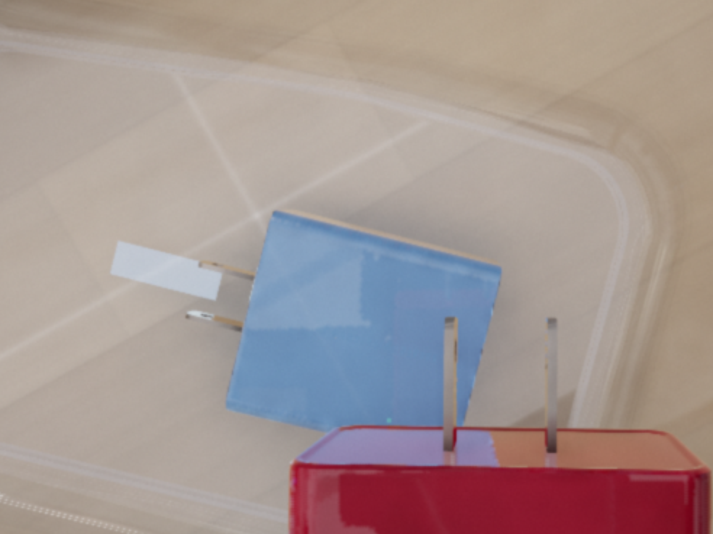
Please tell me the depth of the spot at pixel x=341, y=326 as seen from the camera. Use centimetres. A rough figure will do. Approx. 19 centimetres
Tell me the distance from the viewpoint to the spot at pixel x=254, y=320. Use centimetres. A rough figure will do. Approx. 19 centimetres
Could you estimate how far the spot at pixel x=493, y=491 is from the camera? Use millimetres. Approx. 88 millimetres
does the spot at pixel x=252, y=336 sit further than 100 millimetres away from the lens Yes
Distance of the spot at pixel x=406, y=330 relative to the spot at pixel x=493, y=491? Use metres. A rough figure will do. Approx. 0.10 metres
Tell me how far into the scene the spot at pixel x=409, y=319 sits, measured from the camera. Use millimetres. Approx. 186 millimetres
